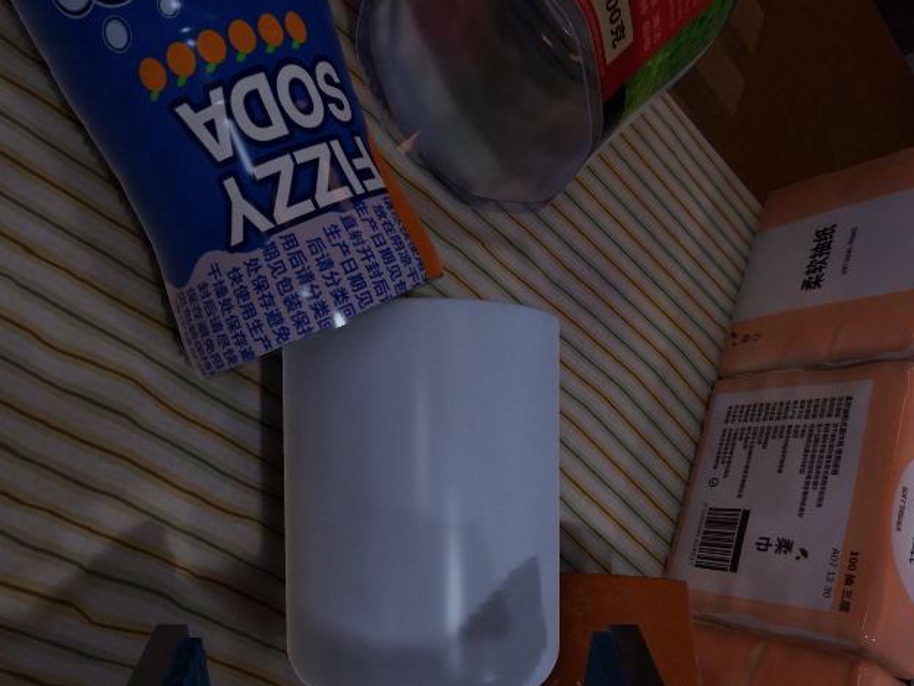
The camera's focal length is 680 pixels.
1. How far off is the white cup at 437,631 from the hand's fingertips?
1.8 cm
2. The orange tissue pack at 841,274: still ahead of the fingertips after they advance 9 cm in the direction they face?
Yep
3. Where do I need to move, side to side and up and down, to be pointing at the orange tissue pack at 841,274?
19.3 cm right; 2.4 cm up
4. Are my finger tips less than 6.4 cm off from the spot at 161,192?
Nope
